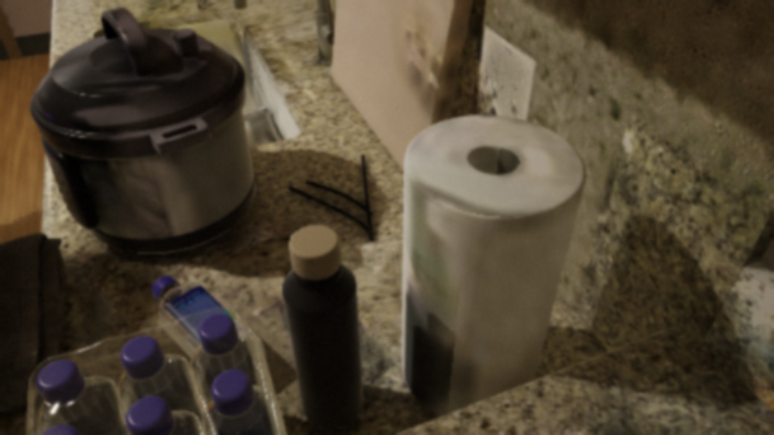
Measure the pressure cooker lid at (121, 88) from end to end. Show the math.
Actual size ~ 22.8 cm
Endpoints: (51, 66), (229, 123)
Size in the image = sqrt((229 - 51)**2 + (123 - 66)**2) = 187 px
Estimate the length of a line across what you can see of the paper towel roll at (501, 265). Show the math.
Actual size ~ 14.3 cm
Endpoints: (402, 264), (563, 267)
Size in the image = sqrt((563 - 402)**2 + (267 - 264)**2) = 161 px
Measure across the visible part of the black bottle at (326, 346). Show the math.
Actual size ~ 6.3 cm
Endpoints: (291, 349), (359, 344)
Size in the image = sqrt((359 - 291)**2 + (349 - 344)**2) = 68 px
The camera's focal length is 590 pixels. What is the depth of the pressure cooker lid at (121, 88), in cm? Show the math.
Depth = focal length * actual size / size in the image = 590 * 22.8 / 187 = 71.9 cm
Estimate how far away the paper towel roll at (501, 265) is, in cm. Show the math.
Depth = focal length * actual size / size in the image = 590 * 14.3 / 161 = 52.4 cm
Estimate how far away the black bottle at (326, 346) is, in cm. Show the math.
Depth = focal length * actual size / size in the image = 590 * 6.3 / 68 = 54.7 cm
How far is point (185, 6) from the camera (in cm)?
154.9
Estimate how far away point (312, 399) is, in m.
0.588
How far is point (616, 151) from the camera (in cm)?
59.6
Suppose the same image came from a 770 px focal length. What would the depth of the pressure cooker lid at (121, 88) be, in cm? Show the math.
Depth = focal length * actual size / size in the image = 770 * 22.8 / 187 = 93.9 cm
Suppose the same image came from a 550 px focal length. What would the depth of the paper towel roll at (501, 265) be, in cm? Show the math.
Depth = focal length * actual size / size in the image = 550 * 14.3 / 161 = 48.9 cm
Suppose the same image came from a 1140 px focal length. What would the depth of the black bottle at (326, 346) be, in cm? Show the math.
Depth = focal length * actual size / size in the image = 1140 * 6.3 / 68 = 105.6 cm
